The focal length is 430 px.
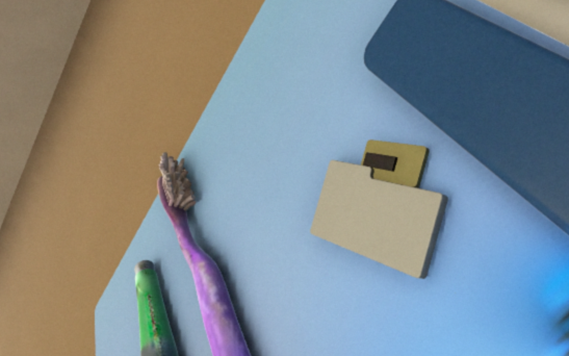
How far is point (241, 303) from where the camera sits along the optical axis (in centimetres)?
15.8

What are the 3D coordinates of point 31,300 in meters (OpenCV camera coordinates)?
(-0.248, 0.120, 0.432)

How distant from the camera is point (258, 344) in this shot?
14.5 cm

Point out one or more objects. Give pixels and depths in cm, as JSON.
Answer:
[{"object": "dark blue battery pack", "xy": [523, 98], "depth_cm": 7.9}, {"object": "beige rectangular block", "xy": [389, 212], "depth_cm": 11.1}, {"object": "green screwdriver", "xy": [151, 334], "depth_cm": 18.2}, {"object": "purple toothbrush", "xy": [234, 351], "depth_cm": 13.9}]

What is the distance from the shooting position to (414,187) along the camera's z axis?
10.6 cm

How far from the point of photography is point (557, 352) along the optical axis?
0.077 meters

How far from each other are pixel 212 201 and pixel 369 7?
0.104 meters

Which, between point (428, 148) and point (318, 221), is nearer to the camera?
point (428, 148)

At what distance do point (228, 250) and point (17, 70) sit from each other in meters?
0.597

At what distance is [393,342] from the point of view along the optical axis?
104 millimetres

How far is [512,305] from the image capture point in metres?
0.085

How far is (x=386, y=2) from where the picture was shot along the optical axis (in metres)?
0.135

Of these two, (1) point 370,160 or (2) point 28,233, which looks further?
(2) point 28,233

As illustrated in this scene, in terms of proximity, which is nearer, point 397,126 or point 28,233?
point 397,126

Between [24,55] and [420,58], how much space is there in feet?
2.165

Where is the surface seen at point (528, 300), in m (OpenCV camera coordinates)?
(0.048, 0.024, 0.083)

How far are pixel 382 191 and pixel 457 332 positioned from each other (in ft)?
0.128

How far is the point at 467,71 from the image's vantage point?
3.53 inches
